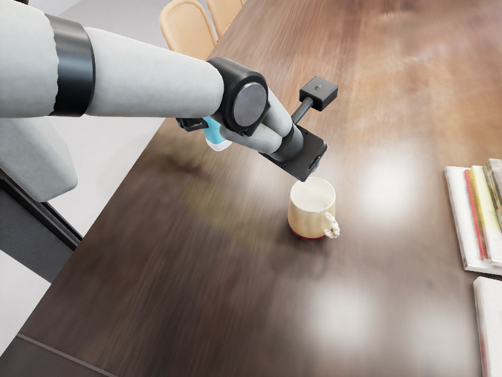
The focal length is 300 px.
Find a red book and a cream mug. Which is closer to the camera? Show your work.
Red book: at (478, 224), depth ≈ 55.2 cm
Cream mug: at (310, 199), depth ≈ 64.0 cm
Comparison: 55.2 < 64.0
Answer: red book
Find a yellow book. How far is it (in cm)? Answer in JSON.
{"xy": [490, 240], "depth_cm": 51.8}
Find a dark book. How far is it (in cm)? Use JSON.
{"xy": [491, 193], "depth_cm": 56.9}
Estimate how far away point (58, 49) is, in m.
0.18
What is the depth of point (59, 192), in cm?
63.6
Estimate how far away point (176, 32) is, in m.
1.53
